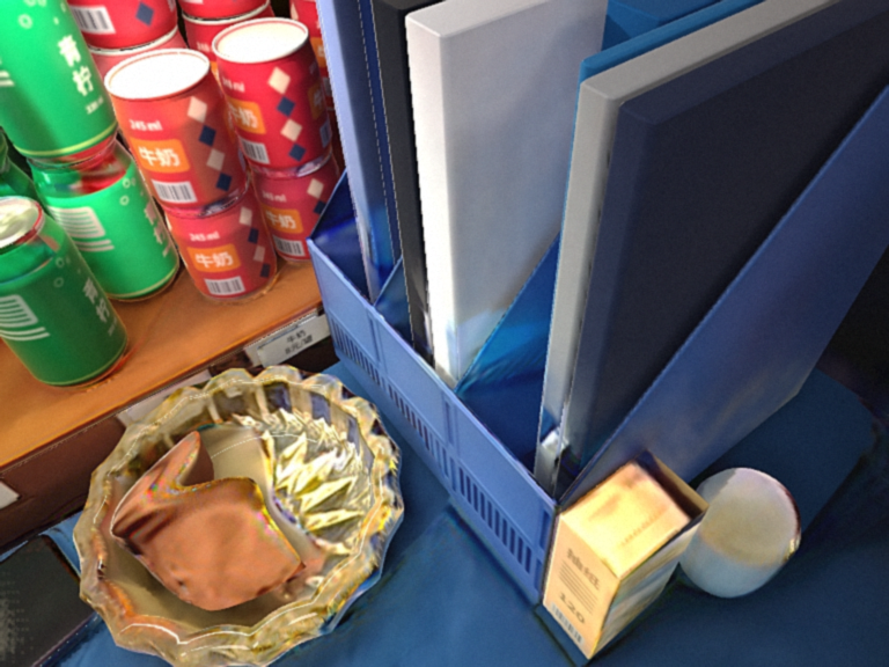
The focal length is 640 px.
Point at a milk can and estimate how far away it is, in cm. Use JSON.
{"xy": [191, 136], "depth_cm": 39.0}
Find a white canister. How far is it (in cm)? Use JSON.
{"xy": [750, 510], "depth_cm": 33.9}
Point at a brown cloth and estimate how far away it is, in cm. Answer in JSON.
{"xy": [185, 540], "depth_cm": 38.2}
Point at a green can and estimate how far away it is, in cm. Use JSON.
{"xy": [63, 298], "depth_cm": 39.3}
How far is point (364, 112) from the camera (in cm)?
34.4
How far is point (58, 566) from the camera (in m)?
0.400
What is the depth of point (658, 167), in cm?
18.1
